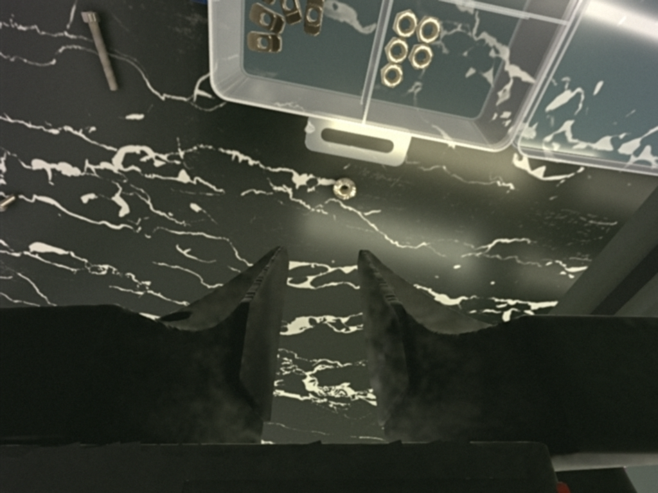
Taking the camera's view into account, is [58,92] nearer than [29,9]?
No

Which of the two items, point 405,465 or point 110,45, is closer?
point 405,465

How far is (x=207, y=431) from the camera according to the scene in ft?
0.203

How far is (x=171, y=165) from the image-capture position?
0.686 feet

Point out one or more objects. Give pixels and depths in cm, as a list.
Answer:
- hammer nut [257, 18]: 15.6 cm
- small nut [407, 33]: 15.7 cm
- screw [94, 18]: 16.2 cm

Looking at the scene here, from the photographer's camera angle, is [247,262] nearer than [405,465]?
No

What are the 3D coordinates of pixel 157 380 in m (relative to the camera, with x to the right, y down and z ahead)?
(-0.021, 0.017, 0.043)

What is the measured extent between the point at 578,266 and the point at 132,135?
0.289m

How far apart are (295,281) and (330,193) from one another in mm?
76

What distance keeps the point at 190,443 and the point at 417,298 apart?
5.9 centimetres

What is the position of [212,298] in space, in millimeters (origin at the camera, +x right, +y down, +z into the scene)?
(-29, 13, 89)

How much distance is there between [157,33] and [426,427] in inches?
7.80

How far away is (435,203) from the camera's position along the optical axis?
0.213 metres

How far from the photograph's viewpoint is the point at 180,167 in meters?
0.209

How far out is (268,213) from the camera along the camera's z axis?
8.83 inches

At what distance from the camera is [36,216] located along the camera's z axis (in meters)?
0.237

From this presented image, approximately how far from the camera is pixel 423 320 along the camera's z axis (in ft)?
0.242

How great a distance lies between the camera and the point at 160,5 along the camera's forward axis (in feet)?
0.533
